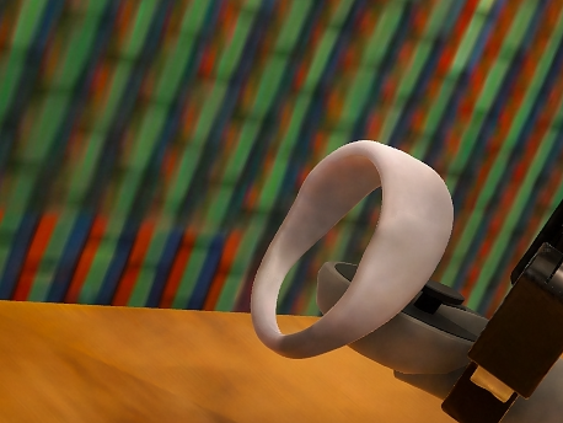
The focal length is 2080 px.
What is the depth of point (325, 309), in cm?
80.0
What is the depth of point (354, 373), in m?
0.939
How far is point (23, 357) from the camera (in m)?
0.813
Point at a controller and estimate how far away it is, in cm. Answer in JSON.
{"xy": [377, 316], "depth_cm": 75.7}
